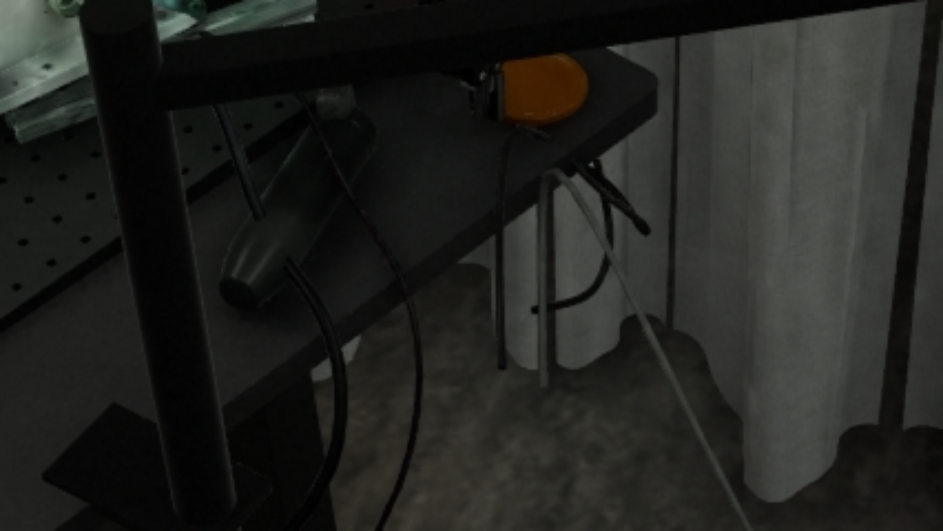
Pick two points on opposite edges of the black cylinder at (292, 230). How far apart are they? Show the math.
True size ~ 3.2 cm
Edge pixels: (266, 213), (311, 243)
Size in the image = sqrt((311 - 266)**2 + (243 - 213)**2) = 54 px
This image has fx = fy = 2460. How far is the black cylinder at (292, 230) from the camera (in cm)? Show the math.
Depth = focal length * true size / size in the image = 2460 * 3.2 / 54 = 145.8 cm
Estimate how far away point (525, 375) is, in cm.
246.8
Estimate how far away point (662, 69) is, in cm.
226.5
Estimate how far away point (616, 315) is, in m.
2.412
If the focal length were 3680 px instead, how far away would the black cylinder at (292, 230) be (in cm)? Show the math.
Depth = focal length * true size / size in the image = 3680 * 3.2 / 54 = 218.1 cm
